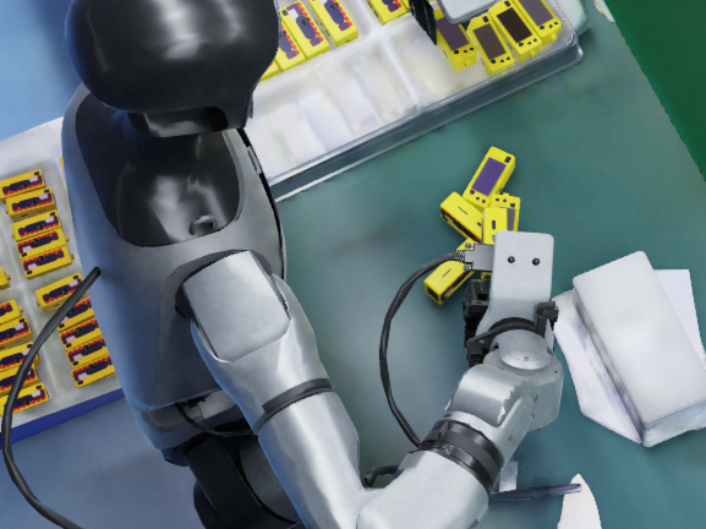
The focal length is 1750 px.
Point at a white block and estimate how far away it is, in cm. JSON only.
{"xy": [639, 333], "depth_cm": 151.3}
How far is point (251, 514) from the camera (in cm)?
162.8
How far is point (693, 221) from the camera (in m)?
1.62
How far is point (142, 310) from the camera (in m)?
1.30
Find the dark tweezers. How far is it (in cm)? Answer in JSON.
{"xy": [552, 490], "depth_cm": 152.2}
